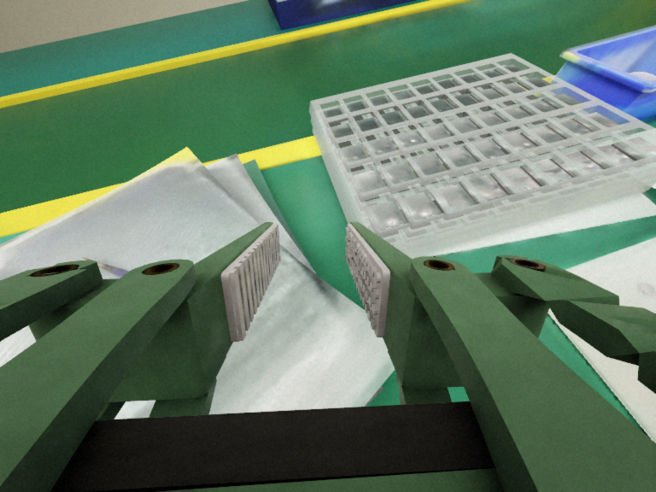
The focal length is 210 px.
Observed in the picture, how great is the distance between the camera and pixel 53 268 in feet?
0.136

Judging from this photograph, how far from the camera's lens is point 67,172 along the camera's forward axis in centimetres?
30.8

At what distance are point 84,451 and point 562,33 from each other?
27.91 inches

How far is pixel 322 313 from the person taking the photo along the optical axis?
5.05 inches

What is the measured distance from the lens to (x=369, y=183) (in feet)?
0.598

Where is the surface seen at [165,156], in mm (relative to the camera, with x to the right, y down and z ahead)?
(-240, -132, 305)

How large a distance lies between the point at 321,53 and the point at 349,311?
54.4 centimetres

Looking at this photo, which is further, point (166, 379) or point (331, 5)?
point (331, 5)

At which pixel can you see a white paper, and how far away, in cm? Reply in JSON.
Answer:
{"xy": [638, 202], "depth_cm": 18.9}

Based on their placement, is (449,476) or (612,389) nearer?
(449,476)

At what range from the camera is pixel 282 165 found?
0.859 feet

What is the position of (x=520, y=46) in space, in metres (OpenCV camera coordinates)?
(0.346, -0.358, 0.371)

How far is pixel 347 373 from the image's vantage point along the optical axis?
11.3 cm

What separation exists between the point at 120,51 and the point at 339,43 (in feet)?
1.923

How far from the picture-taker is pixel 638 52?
26.5 centimetres

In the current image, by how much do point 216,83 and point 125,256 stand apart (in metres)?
0.428

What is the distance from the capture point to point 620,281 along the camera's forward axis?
0.513 feet

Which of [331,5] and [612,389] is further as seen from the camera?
[331,5]
